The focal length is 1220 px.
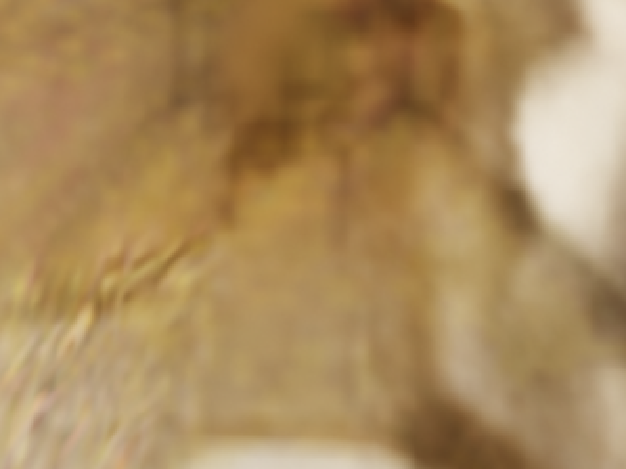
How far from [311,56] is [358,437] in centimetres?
3.5

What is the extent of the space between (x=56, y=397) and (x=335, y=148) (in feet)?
0.118

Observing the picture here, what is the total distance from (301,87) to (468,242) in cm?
2.3

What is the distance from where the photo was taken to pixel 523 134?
8.7 centimetres

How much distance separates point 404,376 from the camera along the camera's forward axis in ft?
0.289

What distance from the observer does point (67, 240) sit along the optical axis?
88mm

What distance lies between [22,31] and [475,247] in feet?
0.117

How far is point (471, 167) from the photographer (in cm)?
9.3

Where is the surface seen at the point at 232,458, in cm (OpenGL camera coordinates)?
(-0.6, -1.6, -8.5)

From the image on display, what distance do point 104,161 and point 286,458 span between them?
27 millimetres

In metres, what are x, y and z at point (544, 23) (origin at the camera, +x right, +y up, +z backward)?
(0.015, 0.014, -0.080)

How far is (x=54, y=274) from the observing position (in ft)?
0.282

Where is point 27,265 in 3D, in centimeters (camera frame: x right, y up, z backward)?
(-2.0, -0.2, -8.5)

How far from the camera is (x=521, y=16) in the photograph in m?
0.082

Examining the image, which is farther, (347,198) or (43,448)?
(347,198)

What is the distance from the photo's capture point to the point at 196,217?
0.323 feet

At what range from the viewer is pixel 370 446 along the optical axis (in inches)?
3.39

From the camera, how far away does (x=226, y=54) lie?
0.341 feet
